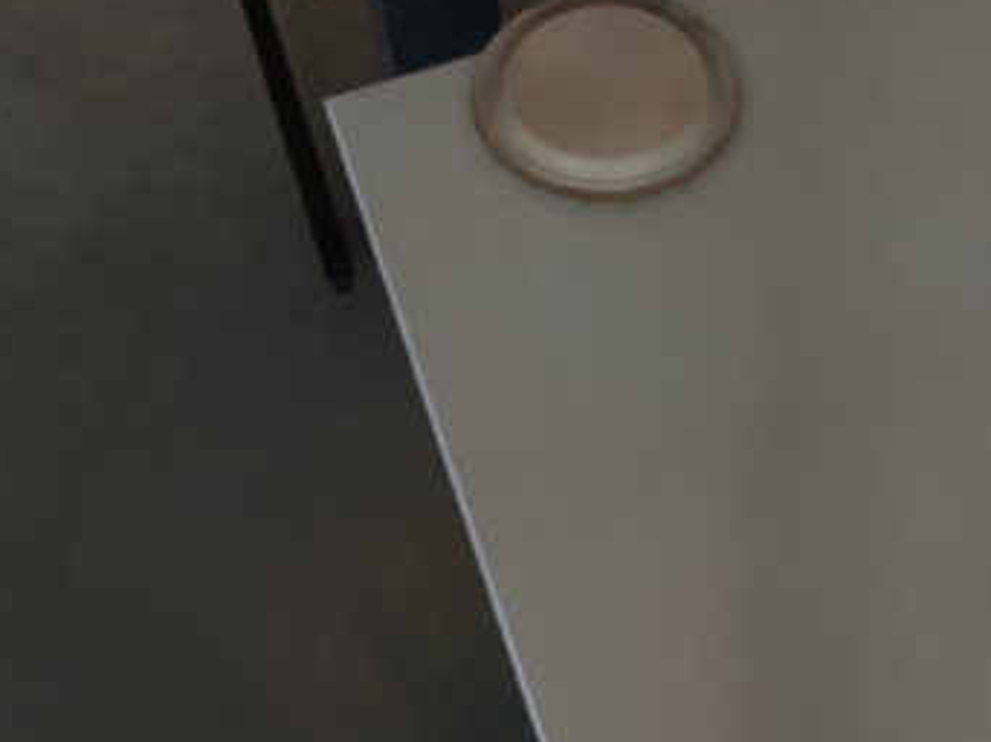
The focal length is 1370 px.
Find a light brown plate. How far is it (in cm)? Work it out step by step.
Location: (575, 79)
Endpoints: (469, 94), (741, 94)
Apparent span = 741 - 469 = 272 px
Physical span ~ 23.0 cm
Distance from the camera = focal length * physical span / apparent span = 1370 * 23.0 / 272 = 115.8 cm
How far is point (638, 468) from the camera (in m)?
0.98
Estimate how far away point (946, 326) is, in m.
1.01
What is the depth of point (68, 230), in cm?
207.8
